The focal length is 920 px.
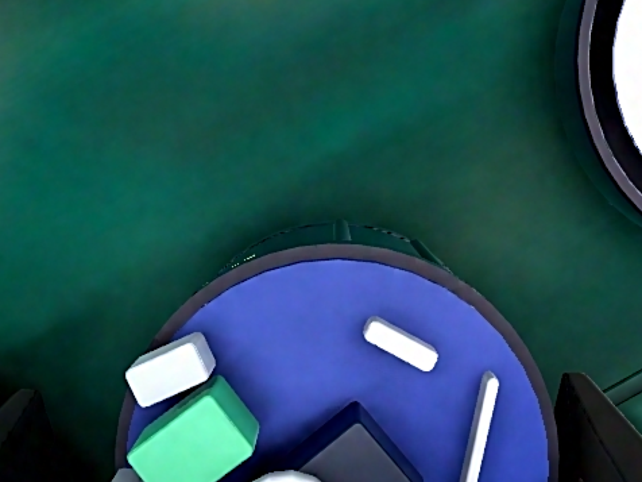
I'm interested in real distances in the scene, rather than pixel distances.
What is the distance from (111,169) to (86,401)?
0.043 metres

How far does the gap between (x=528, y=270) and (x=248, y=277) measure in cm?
6.8

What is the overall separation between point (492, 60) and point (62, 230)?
0.082m

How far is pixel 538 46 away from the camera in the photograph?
162 mm

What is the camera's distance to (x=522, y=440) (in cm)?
11.7

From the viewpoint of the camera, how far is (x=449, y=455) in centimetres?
11.7

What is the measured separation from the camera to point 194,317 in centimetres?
11.6

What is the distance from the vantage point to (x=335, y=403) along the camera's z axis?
11.7 cm

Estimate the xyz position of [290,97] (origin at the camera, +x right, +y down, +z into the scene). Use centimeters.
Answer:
(-0.5, -2.5, 16.3)

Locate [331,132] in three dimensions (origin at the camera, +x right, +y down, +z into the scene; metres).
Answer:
(0.002, -0.019, 0.164)

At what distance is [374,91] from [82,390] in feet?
0.248

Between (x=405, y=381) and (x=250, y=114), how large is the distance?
0.066m

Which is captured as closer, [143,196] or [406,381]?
[406,381]

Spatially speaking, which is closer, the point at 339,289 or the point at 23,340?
the point at 339,289

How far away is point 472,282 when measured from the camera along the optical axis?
0.546ft

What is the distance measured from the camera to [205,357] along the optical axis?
4.39 inches

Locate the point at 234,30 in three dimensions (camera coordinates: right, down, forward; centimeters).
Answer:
(-1.5, -3.7, 16.2)

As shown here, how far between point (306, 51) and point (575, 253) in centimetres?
6.0

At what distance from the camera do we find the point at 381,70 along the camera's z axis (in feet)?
0.534

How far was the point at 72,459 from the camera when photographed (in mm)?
171
